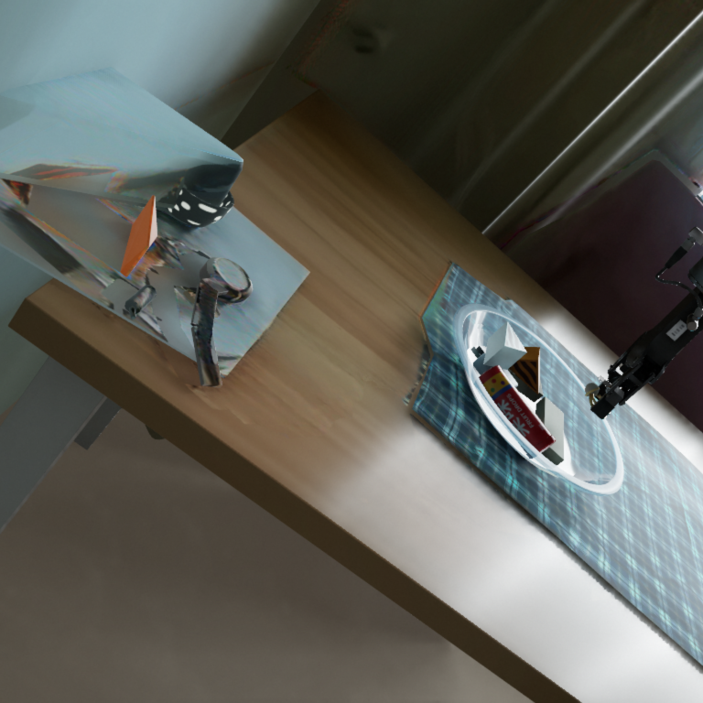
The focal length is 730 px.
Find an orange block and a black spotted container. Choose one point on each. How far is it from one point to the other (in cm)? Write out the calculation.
Orange block: pixel (146, 238), depth: about 45.0 cm
Black spotted container: pixel (199, 214), depth: about 52.9 cm
Offset across the image: about 3.1 cm
Depth offset = 52.9 - 45.0 = 7.9 cm
Distance = sqrt(offset across the image^2 + depth offset^2) = sqrt(3.1^2 + 7.9^2) = 8.5 cm
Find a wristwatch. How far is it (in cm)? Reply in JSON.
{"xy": [235, 285], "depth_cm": 51.0}
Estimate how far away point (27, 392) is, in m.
0.459
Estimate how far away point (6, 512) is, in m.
0.514
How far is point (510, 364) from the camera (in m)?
0.715
